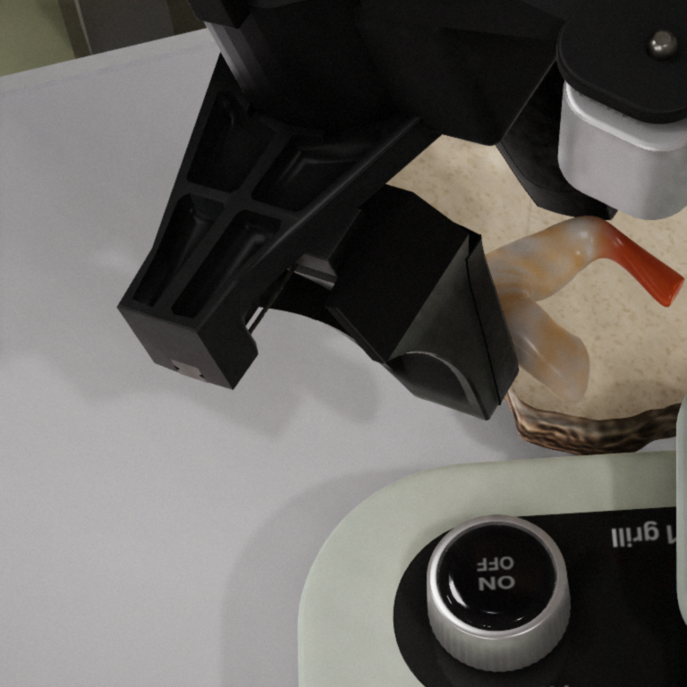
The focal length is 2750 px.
Query: how far away is point (x=435, y=631) from the camera in this shot
Report lengths in centimetres.
Result: 63.5
Query: Between the shrimp at (x=521, y=285) and point (x=661, y=483), how far is it, in centimetres?
Result: 8.3
Query: From where this photo was taken, how far away is the shrimp at (x=521, y=285), in centimetres?
Result: 59.6
Query: Can you measure point (x=385, y=52) to point (x=611, y=449), in centimetres?
Result: 21.5
Query: whats closer to the camera point (x=661, y=483) or point (x=385, y=52)
Result: point (x=385, y=52)
Query: What's the depth of point (x=627, y=177) in this frame, in centimetres?
Result: 46.3
Query: Given point (x=529, y=556) and point (x=471, y=41), return the one closer to the camera.
Result: point (x=471, y=41)
Query: depth from camera for point (x=611, y=449)
Report lengths in centimetres.
Result: 69.1
